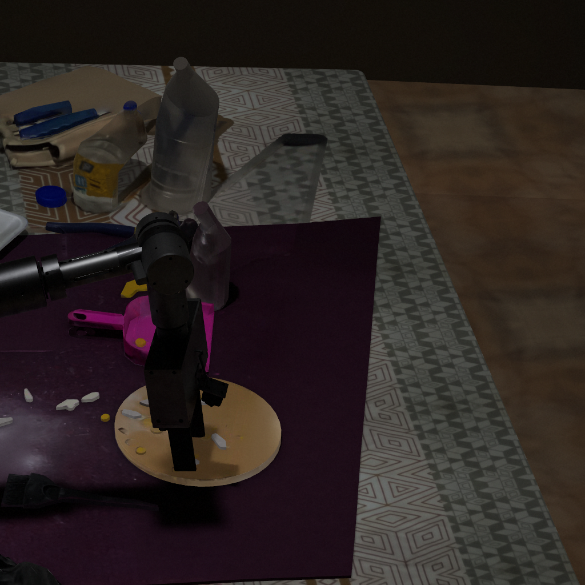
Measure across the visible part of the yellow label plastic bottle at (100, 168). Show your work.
Actual span ≈ 16.8 cm
Opposite edges: (83, 208), (132, 100)
Span in pixels = √((132 - 83)² + (208 - 100)²) = 119 px
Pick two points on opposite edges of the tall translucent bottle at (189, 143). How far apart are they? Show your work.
Actual span ≈ 8.6 cm
Opposite edges: (154, 140), (213, 146)
Span in pixels = √((213 - 154)² + (146 - 140)²) = 59 px
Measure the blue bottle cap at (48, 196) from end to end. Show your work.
Actual span ≈ 4.2 cm
Opposite edges: (36, 196), (66, 196)
Span in pixels = 66 - 36 = 30 px
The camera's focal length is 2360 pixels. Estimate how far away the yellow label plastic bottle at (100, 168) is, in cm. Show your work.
Distance from the camera = focal length · actual span / span in pixels = 2360 · 16.8 / 119 = 333.2 cm
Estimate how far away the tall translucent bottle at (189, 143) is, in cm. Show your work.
Distance from the camera = focal length · actual span / span in pixels = 2360 · 8.6 / 59 = 344.0 cm
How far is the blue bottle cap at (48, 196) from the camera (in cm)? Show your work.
Distance from the camera = focal length · actual span / span in pixels = 2360 · 4.2 / 30 = 330.4 cm
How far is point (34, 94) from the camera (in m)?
3.573
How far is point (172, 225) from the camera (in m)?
2.646
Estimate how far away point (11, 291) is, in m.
2.610
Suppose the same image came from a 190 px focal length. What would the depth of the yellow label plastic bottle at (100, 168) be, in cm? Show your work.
Distance from the camera = focal length · actual span / span in pixels = 190 · 16.8 / 119 = 26.8 cm
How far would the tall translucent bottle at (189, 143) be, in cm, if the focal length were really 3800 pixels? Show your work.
Distance from the camera = focal length · actual span / span in pixels = 3800 · 8.6 / 59 = 553.9 cm
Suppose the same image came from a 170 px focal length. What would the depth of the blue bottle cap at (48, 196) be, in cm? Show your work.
Distance from the camera = focal length · actual span / span in pixels = 170 · 4.2 / 30 = 23.8 cm
